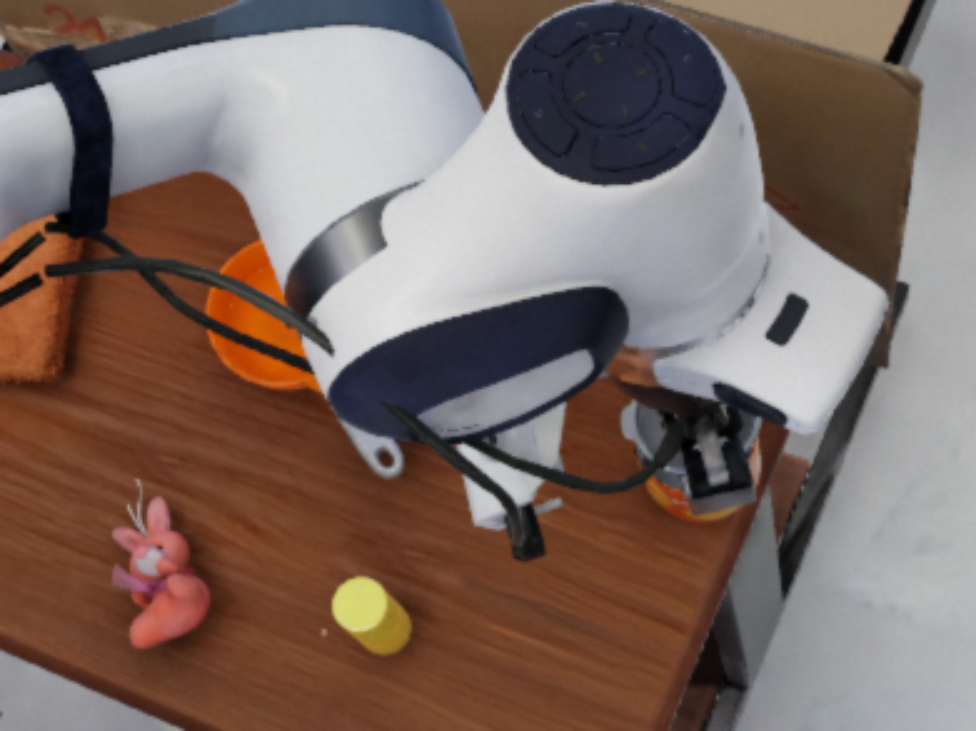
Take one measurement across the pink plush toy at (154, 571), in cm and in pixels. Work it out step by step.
Actual size ~ 4.4 cm
Edge pixels: (114, 586), (189, 559)
Apparent size = sqrt((189 - 114)**2 + (586 - 559)**2) = 80 px
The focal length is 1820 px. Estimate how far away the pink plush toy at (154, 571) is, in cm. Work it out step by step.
Depth = focal length * actual size / apparent size = 1820 * 4.4 / 80 = 100.1 cm
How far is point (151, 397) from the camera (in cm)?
107.6
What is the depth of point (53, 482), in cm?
107.5
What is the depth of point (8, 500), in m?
1.079
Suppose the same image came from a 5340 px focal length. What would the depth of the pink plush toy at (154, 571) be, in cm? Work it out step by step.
Depth = focal length * actual size / apparent size = 5340 * 4.4 / 80 = 293.7 cm
